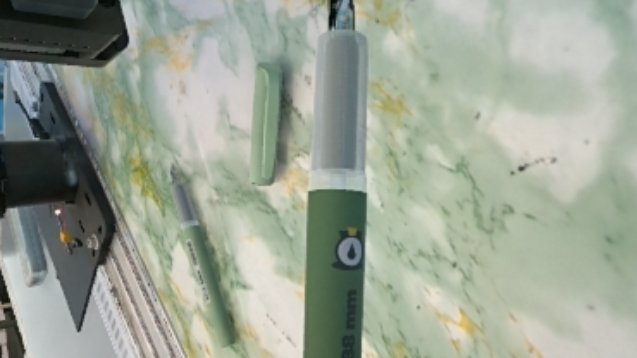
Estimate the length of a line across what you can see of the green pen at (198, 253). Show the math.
Physical size ≈ 12.6 cm
Endpoints: (170, 161), (227, 345)
Size in the image = sqrt((227 - 170)^2 + (345 - 161)^2) = 193 px
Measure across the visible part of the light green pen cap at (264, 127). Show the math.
Physical size ≈ 5.9 cm
Endpoints: (261, 185), (269, 61)
Size in the image = sqrt((269 - 261)^2 + (185 - 61)^2) = 124 px
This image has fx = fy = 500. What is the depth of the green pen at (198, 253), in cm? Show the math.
Distance = focal length * physical size / size in the image = 500 * 12.6 / 193 = 32.6 cm
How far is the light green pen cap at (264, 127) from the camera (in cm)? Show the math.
Distance = focal length * physical size / size in the image = 500 * 5.9 / 124 = 23.8 cm
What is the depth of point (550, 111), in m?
0.149
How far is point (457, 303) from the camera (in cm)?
18.4
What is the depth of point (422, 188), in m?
0.188
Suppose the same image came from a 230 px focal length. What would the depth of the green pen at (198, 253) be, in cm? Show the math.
Distance = focal length * physical size / size in the image = 230 * 12.6 / 193 = 15.0 cm
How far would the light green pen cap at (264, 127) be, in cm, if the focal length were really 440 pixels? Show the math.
Distance = focal length * physical size / size in the image = 440 * 5.9 / 124 = 20.9 cm
